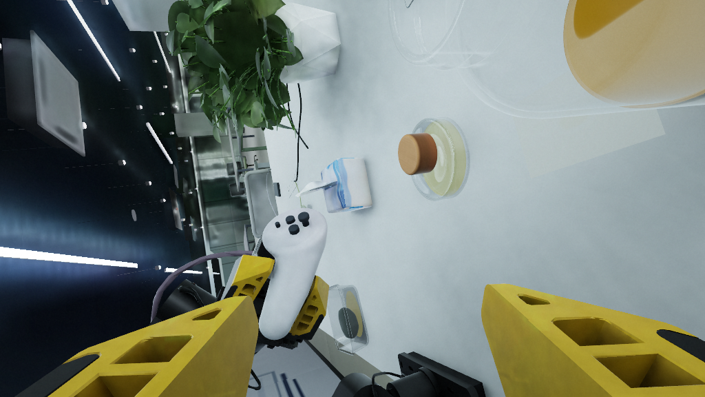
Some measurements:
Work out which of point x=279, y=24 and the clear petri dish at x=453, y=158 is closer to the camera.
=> the clear petri dish at x=453, y=158
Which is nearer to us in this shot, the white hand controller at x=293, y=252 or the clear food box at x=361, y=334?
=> the white hand controller
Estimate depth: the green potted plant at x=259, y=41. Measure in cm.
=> 58 cm
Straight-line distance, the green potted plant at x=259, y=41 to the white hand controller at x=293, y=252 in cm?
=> 42 cm
